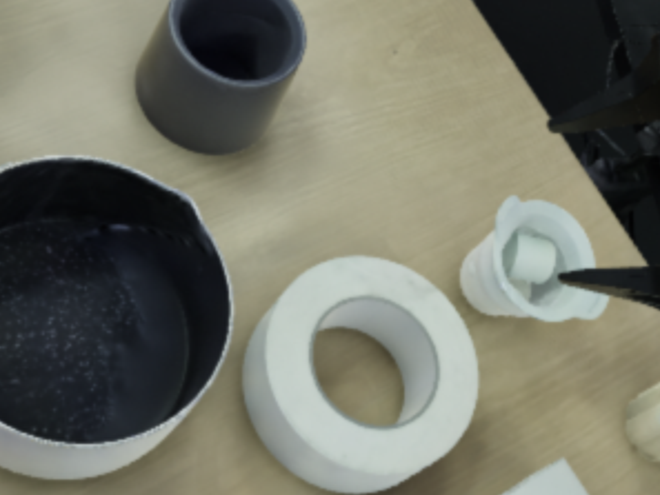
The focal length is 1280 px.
<question>Determine whether point [83, 183] is located at a distance greater than 180 cm from the camera. Answer yes or no.</question>
<answer>no</answer>
<question>Work out how far the white saucepan at [116, 345] is from the camera's viewpoint. (in cm) Digits only.</question>
<answer>74.4</answer>
<question>Which object lies further away from the lens, the dark grey cup at [245, 56] or point [296, 365]?</question>
<answer>dark grey cup at [245, 56]</answer>
<question>What depth would a depth sensor at the camera report for point [458, 371]? (in cm) Digits only.</question>
<answer>76.2</answer>
<question>I want to know how far the white saucepan at [116, 345] is from point [194, 96]. (in cm) Digits only.</question>
<answer>15.5</answer>
<question>If I drew a straight line from point [296, 365] to the dark grey cup at [245, 56], how long would it be? (in cm) Digits only.</question>
<answer>22.8</answer>
<question>For the log: distance between point [458, 371] and point [27, 276]? (in cm) Digits only.</question>
<answer>25.9</answer>
<question>Q: distance between point [32, 263] and point [83, 183]? (in cm) Digits only.</question>
<answer>6.1</answer>
